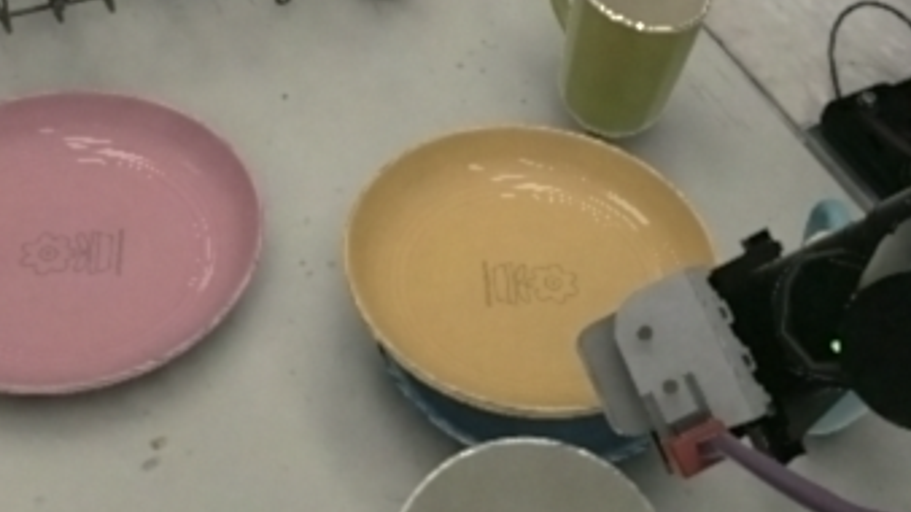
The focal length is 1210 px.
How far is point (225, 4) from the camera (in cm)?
80.9
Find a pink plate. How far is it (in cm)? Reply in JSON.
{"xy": [39, 198], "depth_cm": 67.0}
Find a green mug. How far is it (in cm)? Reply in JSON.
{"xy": [623, 9], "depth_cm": 80.7}
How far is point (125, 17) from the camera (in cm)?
78.1
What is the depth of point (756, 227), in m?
0.777
